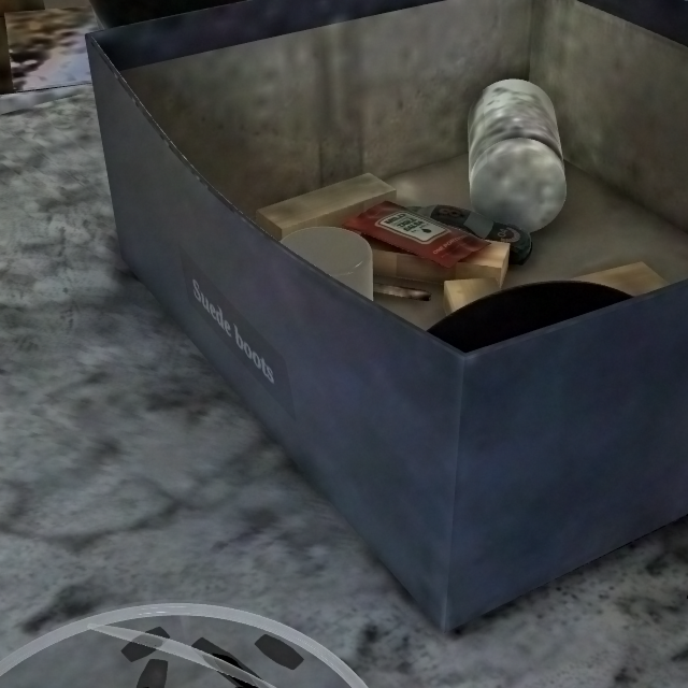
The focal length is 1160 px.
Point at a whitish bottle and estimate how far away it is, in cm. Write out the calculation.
Location: (493, 105)
Edge pixels: (467, 132), (556, 122)
Size in the image = √((556 − 467)² + (132 − 122)²) = 90 px
Physical size ≈ 4.9 cm
Distance from the camera = focal length × physical size ÷ size in the image = 1160 × 4.9 ÷ 90 = 63.2 cm
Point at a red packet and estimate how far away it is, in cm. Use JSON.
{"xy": [439, 247], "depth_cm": 56.5}
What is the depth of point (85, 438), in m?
0.487
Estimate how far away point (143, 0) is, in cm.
88.8
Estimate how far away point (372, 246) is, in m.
0.578
